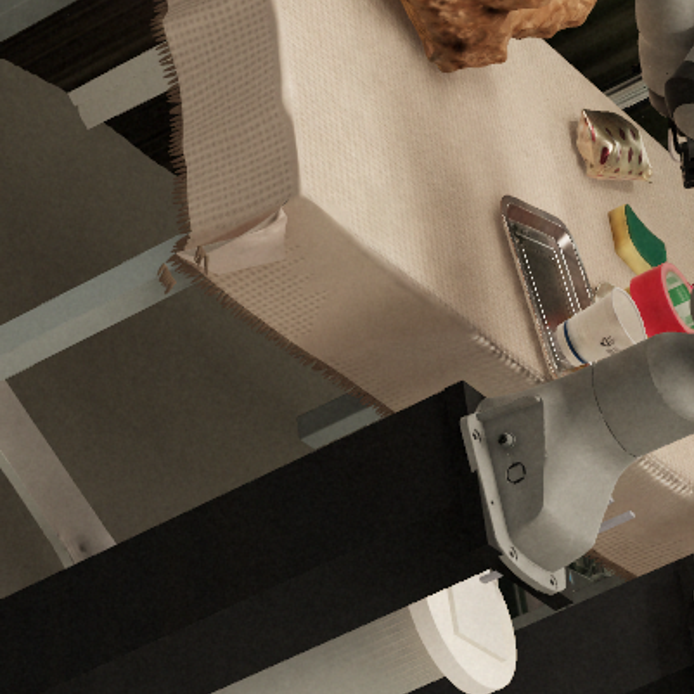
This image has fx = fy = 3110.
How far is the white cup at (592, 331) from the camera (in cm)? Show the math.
Physical size ≈ 10.4 cm
Edge pixels: (560, 348), (637, 309)
Size in pixels = √((637 − 560)² + (348 − 309)²) = 86 px
Depth = focal length × physical size / size in pixels = 3110 × 10.4 / 86 = 376.1 cm
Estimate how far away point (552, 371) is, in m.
3.521
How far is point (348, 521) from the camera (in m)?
3.291
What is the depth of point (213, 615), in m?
3.335
